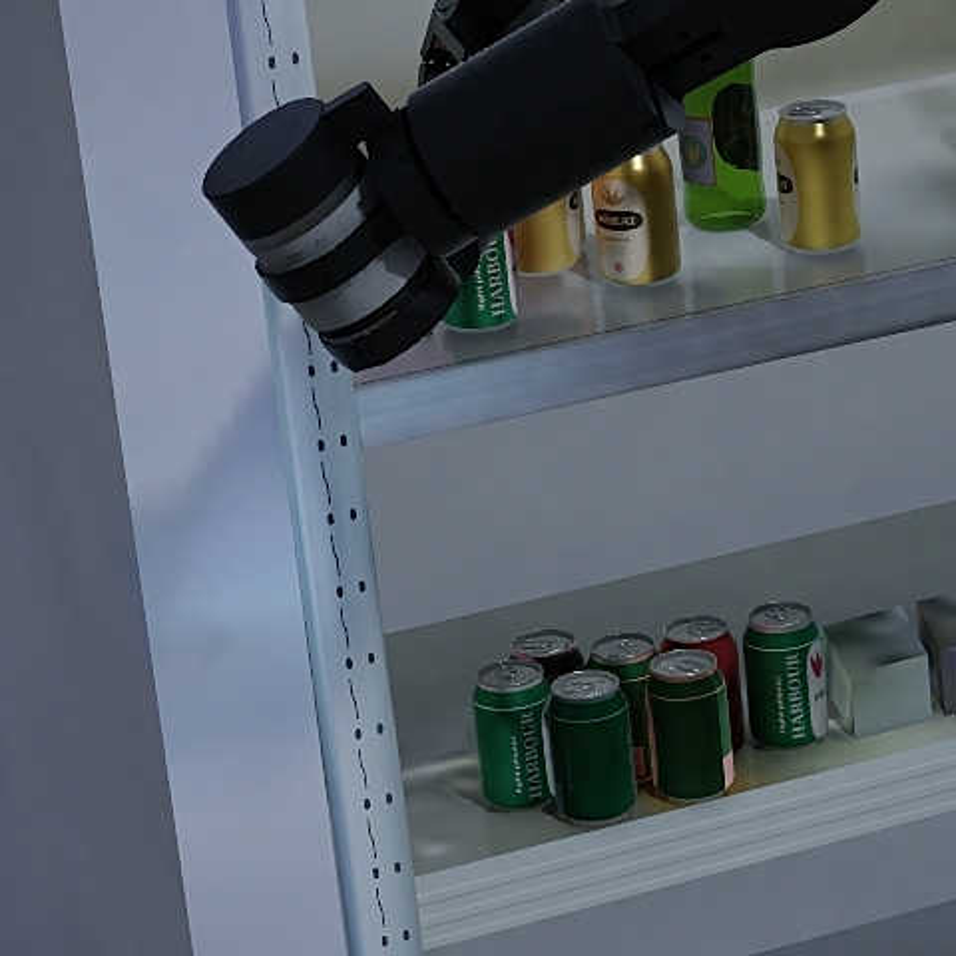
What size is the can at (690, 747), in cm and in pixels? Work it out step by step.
Actual size ≈ 12.5 cm
Edge pixels: (681, 649), (695, 802)
Size in the image = √((695 − 681)² + (802 − 649)²) = 154 px
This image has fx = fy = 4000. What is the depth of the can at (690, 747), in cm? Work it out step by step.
Distance from the camera = focal length × actual size ÷ size in the image = 4000 × 12.5 ÷ 154 = 324.7 cm
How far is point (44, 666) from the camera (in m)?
3.399
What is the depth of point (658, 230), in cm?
315.6
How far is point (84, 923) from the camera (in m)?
3.476
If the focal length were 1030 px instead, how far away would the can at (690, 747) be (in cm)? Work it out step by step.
Distance from the camera = focal length × actual size ÷ size in the image = 1030 × 12.5 ÷ 154 = 83.6 cm
